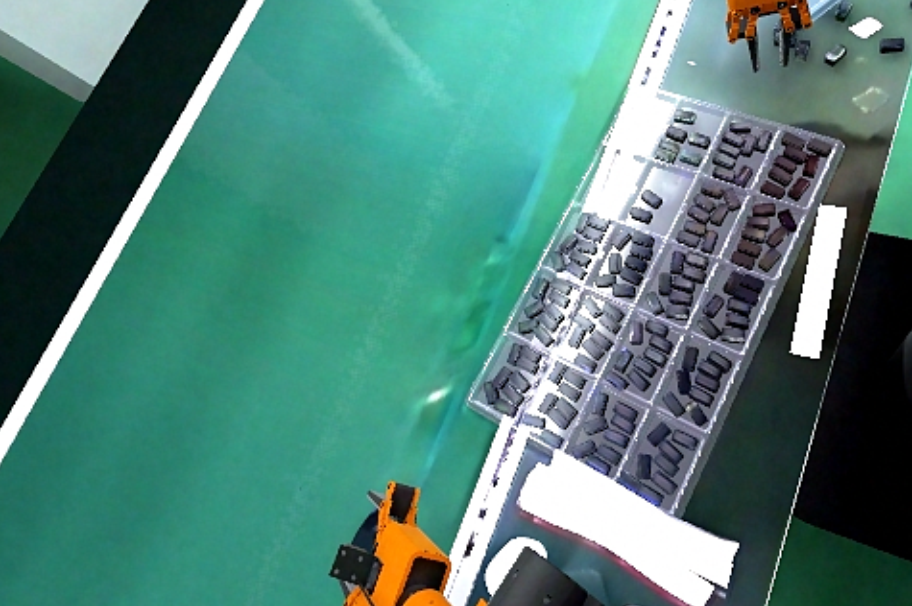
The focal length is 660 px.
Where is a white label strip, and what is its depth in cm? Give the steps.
Position in the image: (826, 246)
Edge pixels: (804, 355), (832, 207)
Apparent size = √((832 − 804)² + (355 − 207)²) = 151 px
True size ≈ 18.4 cm
Distance from the camera = focal length × true size / apparent size = 660 × 18.4 / 151 = 80.4 cm
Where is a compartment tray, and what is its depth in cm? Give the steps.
Position in the image: (573, 365)
Edge pixels: (573, 458), (729, 109)
Apparent size = √((729 − 573)² + (458 − 109)²) = 382 px
True size ≈ 48.4 cm
Distance from the camera = focal length × true size / apparent size = 660 × 48.4 / 382 = 83.6 cm
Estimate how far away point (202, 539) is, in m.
0.901
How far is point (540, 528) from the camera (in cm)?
76.5
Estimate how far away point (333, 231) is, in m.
1.025
